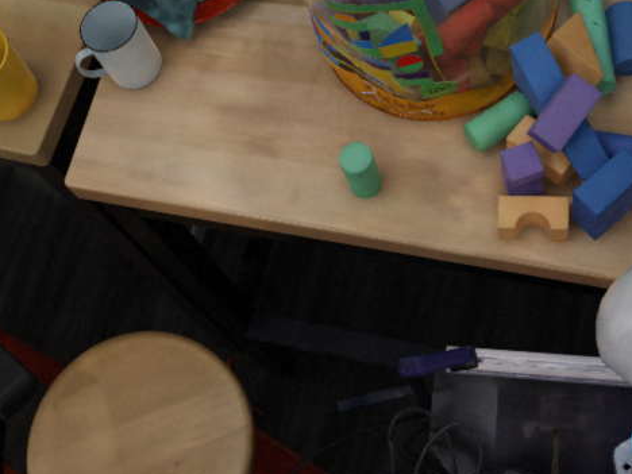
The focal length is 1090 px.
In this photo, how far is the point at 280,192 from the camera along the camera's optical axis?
1.287 meters

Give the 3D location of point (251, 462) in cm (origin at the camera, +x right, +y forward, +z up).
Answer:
(-8.9, 150.8, -31.1)

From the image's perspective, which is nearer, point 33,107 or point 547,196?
point 547,196

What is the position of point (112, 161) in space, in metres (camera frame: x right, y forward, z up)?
(-0.252, 1.349, 0.094)

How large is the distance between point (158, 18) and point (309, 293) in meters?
1.055

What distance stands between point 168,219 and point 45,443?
401 mm

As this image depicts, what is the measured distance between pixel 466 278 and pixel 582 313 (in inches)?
9.67

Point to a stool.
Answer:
(120, 436)

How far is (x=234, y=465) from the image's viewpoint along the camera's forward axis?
1.501m

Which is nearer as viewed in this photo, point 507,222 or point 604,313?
point 604,313

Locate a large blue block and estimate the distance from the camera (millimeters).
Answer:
(615,192), 1124 millimeters

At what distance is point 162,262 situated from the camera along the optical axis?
1636mm

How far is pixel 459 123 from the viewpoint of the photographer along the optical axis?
4.176ft

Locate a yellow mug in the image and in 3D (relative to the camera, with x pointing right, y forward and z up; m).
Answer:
(2, 92), at (-0.387, 1.340, 0.178)

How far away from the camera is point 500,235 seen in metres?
1.198

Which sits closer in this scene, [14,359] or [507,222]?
[14,359]

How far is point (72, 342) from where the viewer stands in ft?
7.856

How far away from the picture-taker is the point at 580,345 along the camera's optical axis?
2.190 m

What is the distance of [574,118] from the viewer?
3.725 feet

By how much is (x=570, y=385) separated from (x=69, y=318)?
148.5cm
